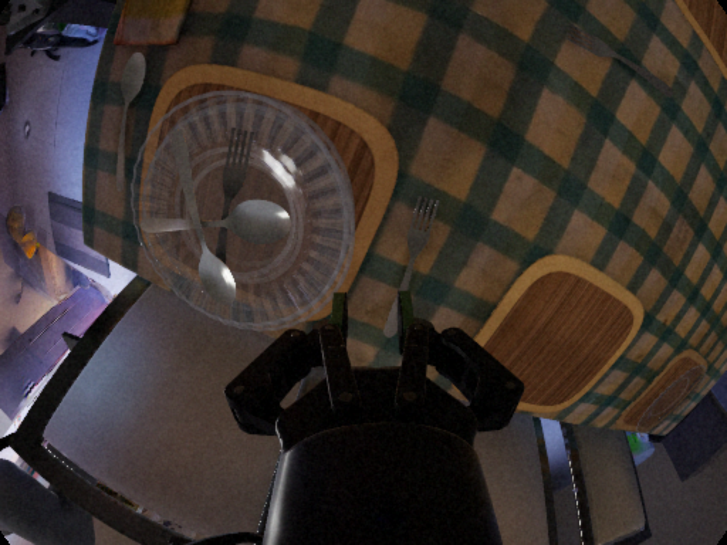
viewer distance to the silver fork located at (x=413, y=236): 30.0 centimeters
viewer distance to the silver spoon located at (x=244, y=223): 24.7 centimeters
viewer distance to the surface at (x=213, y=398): 30.6 centimeters
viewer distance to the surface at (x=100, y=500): 16.1 centimeters
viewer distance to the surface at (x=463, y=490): 6.4 centimeters
